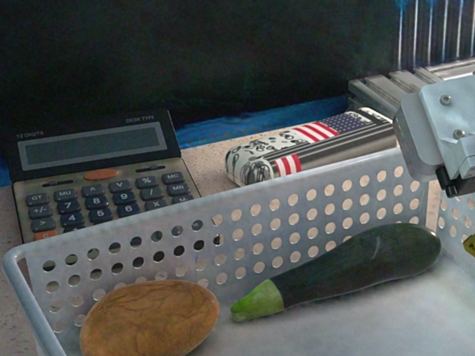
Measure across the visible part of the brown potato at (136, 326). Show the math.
Physical size ≈ 9.0 cm
Opposite edges: (79, 336), (218, 313)
Apparent size = √((218 − 79)² + (336 − 313)²) = 141 px
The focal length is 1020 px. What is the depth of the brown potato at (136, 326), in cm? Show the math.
Distance from the camera = focal length × physical size / apparent size = 1020 × 9.0 / 141 = 65.1 cm
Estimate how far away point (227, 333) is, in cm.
69.0
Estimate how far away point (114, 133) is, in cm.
89.3
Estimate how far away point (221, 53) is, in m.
1.004
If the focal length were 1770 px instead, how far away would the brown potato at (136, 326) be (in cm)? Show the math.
Distance from the camera = focal length × physical size / apparent size = 1770 × 9.0 / 141 = 113.0 cm
